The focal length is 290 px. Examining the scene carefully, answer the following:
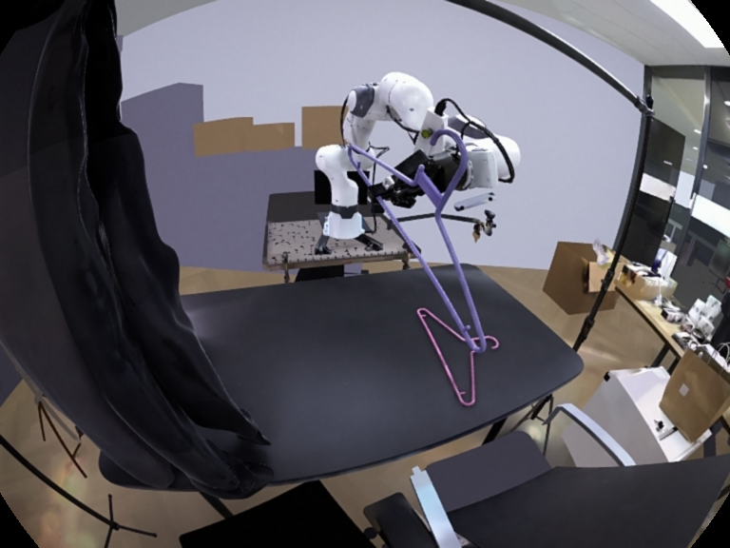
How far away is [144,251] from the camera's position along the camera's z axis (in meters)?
0.27

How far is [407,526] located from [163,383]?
53.6 centimetres

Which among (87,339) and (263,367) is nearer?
(87,339)

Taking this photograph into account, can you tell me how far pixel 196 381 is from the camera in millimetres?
321

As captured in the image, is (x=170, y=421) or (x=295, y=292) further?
(x=295, y=292)

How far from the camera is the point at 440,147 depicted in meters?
0.51

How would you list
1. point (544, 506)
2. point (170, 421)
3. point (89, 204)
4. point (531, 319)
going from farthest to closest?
point (531, 319), point (544, 506), point (170, 421), point (89, 204)

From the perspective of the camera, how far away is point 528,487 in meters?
0.58

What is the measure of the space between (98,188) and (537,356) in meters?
1.01

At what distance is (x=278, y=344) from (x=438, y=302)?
54.1cm

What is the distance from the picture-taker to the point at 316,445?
0.51 metres

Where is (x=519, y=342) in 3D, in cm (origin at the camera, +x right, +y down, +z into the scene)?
(47.2, 20.8, 79.4)

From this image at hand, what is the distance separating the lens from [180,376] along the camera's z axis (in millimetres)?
311

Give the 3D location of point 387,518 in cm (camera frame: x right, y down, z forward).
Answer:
(4.7, 50.8, 46.2)

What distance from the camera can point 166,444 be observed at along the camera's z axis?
26.9 cm

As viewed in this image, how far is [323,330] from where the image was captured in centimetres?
82.0

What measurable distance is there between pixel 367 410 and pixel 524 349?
1.654ft
